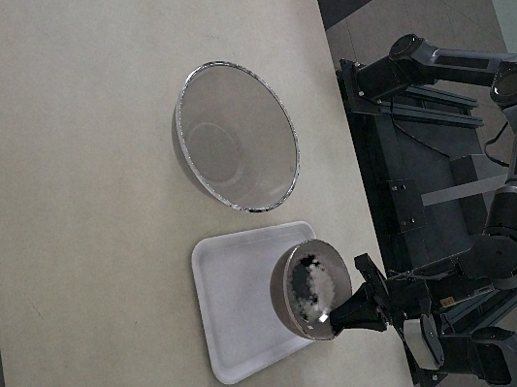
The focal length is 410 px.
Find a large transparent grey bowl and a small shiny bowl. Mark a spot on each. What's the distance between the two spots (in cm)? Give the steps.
Large transparent grey bowl: pixel (222, 150), depth ~ 63.9 cm
Small shiny bowl: pixel (305, 289), depth ~ 60.3 cm
Gap across the image ~ 24.2 cm
Depth gap = 63.9 - 60.3 = 3.6 cm
Distance = sqrt(gap across the image**2 + depth gap**2) = sqrt(24.2**2 + 3.6**2) = 24.5 cm
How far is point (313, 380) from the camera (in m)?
0.66
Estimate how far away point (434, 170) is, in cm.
116.5
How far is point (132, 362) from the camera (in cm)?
47.2
